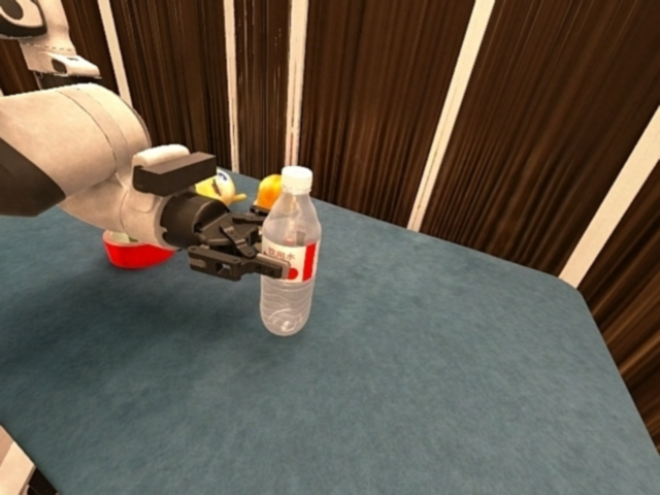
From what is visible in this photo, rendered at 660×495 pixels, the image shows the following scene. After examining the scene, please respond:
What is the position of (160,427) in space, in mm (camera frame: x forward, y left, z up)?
(280, 173, -184)

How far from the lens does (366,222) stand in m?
0.766

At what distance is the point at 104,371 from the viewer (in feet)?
1.054

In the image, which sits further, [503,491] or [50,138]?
[503,491]

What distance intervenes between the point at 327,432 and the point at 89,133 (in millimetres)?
396

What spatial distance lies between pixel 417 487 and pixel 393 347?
16.4 centimetres

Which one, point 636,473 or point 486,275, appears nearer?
point 636,473

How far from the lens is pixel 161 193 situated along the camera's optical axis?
28.8cm

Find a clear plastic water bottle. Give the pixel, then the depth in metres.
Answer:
(285,306), 0.336 metres

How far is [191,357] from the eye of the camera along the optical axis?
0.351 metres

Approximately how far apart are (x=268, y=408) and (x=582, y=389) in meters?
0.428

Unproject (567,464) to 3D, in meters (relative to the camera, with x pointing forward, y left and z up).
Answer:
(0.298, -0.258, -0.236)

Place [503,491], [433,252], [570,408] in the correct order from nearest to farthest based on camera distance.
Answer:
[503,491]
[570,408]
[433,252]

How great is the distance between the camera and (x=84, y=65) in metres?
0.590

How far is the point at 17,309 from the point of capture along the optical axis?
1.243 feet

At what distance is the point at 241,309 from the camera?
0.430 metres

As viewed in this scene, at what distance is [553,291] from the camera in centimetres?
58.5

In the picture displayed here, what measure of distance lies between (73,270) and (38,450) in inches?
11.79
